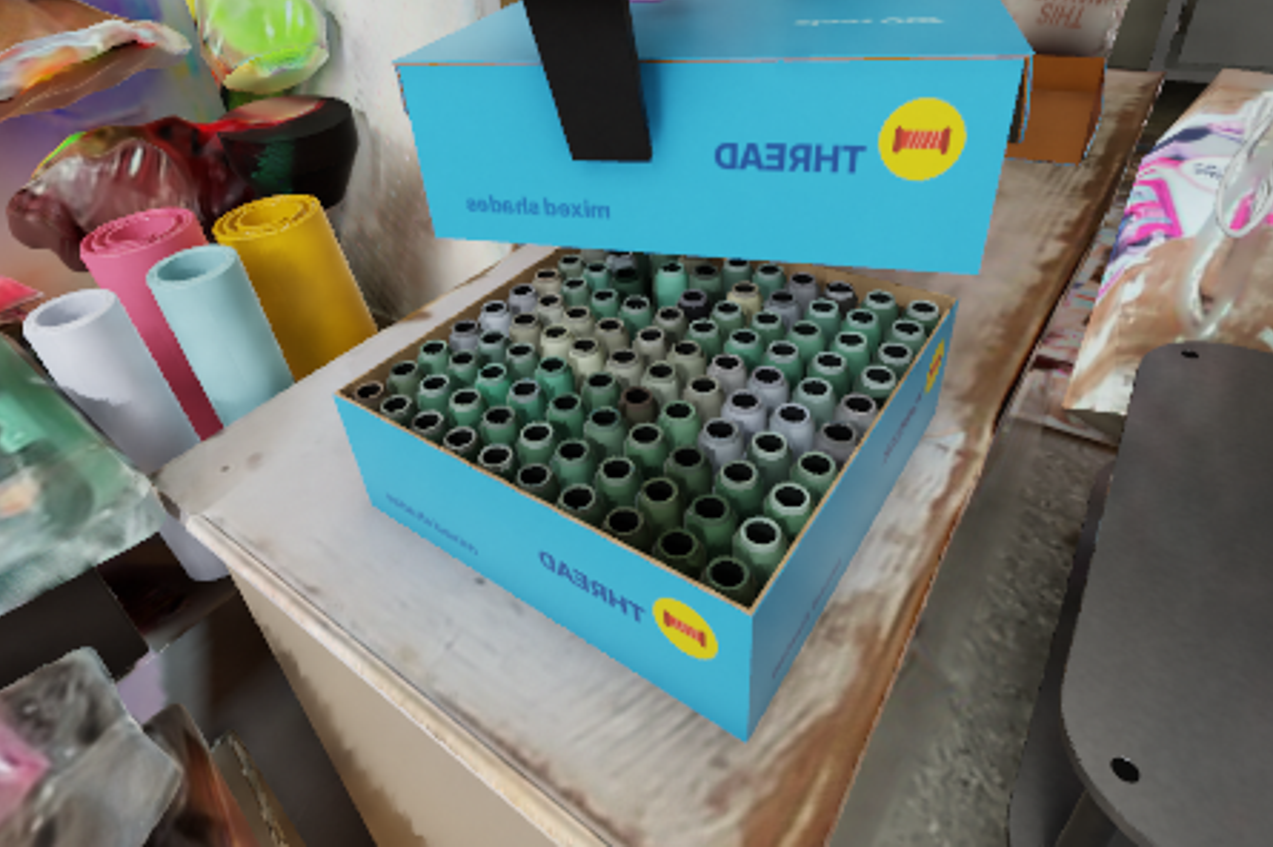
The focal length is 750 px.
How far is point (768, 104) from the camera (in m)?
0.218
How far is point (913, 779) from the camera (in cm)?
65.8
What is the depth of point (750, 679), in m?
0.214
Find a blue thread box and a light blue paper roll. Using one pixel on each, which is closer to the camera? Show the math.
Blue thread box: at (682, 639), depth: about 22.5 cm
Light blue paper roll: at (230, 373), depth: about 39.9 cm
Comparison: 22.5 < 39.9
Closer to the camera: blue thread box
